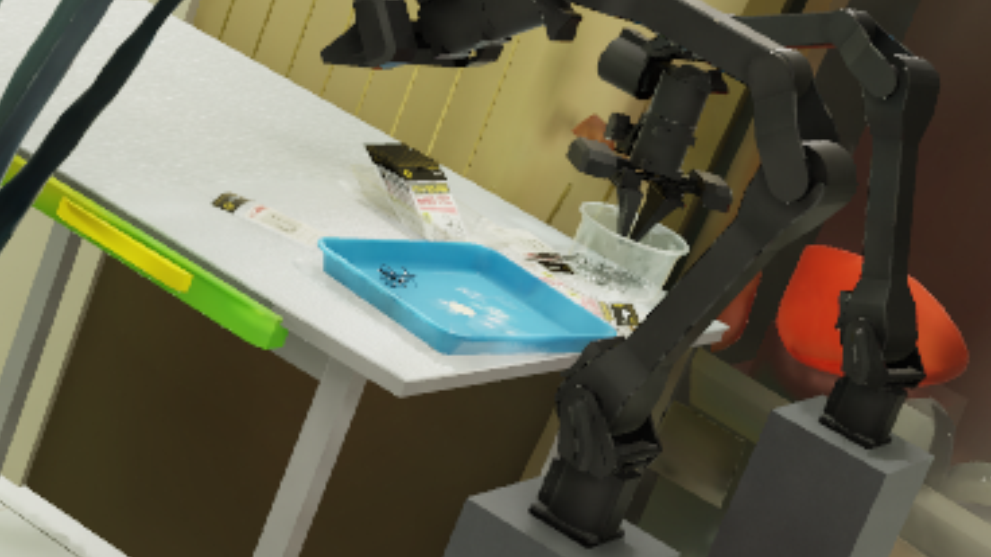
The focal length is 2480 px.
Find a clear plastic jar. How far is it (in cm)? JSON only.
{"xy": [596, 240], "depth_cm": 274.0}
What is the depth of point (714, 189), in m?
2.765
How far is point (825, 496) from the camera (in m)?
2.548
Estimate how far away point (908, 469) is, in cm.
257.3
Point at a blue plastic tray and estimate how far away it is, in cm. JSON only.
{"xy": [537, 316], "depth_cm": 256.2}
